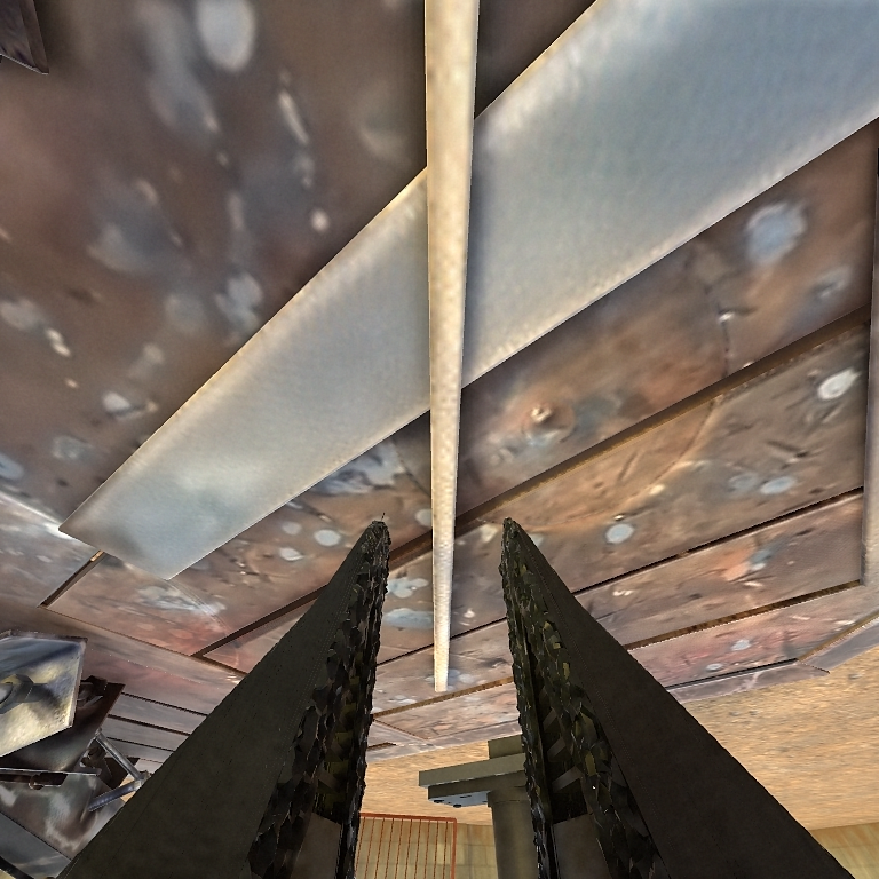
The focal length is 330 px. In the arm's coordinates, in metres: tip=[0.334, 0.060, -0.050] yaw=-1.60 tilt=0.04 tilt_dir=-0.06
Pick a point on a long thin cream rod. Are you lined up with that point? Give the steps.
Long thin cream rod: at (448, 63)
Where the gripper would land: (443, 509)
Offset right in the image ~ 0.000 m
Offset up in the image ~ 0.102 m
Image right, in the arm's axes = (cos(yaw), sin(yaw)) = (cos(-1.60), sin(-1.60)) = (-0.029, -1.000)
Image up, in the arm's axes = (-sin(yaw), cos(yaw)) = (1.000, -0.029)
Move = offset right * image right + offset up * image up = 0.000 * (-0.029, -1.000) + 0.102 * (1.000, -0.029) = (0.102, -0.003) m
Goal = tip + move = (0.334, 0.060) + (0.102, -0.003) = (0.436, 0.057) m
Length of the move = sqrt(0.102**2 + (-0.003)**2) = 0.102 m
Lined up (within 0.02 m)? 0.102 >= 0.02, so no
